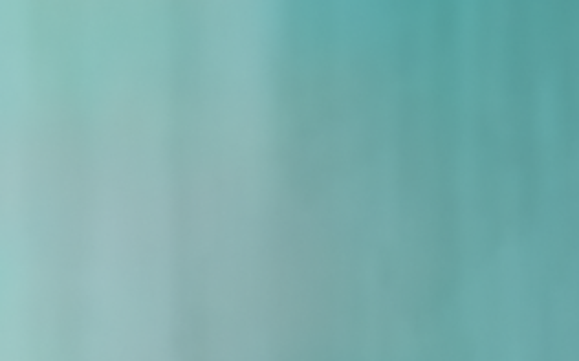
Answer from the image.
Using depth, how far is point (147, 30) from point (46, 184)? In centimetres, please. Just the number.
0.6
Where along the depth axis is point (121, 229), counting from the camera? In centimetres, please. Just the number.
5.2
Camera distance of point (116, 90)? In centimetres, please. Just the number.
5.2
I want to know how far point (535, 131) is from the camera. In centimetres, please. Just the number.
5.4
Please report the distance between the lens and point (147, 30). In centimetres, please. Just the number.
5.2
